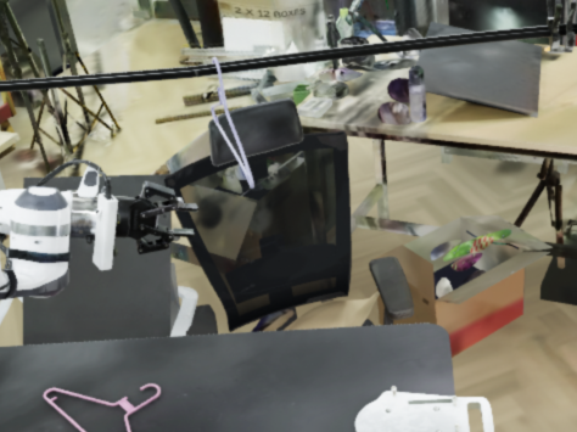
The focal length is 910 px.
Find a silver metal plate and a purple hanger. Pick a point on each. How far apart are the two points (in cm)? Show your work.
Silver metal plate: at (401, 430), depth ≈ 187.1 cm
Purple hanger: at (251, 180), depth ≈ 168.7 cm
Gap in the image plane ≈ 58.6 cm
Depth gap = 187.1 − 168.7 = 18.4 cm
Total distance = √(gap in the image plane² + depth gap²) = √(58.6² + 18.4²) = 61.4 cm
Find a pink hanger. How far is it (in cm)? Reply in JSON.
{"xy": [125, 407], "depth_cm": 205.0}
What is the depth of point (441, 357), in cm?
208.2
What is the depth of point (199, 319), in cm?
247.1
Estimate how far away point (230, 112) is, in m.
2.404
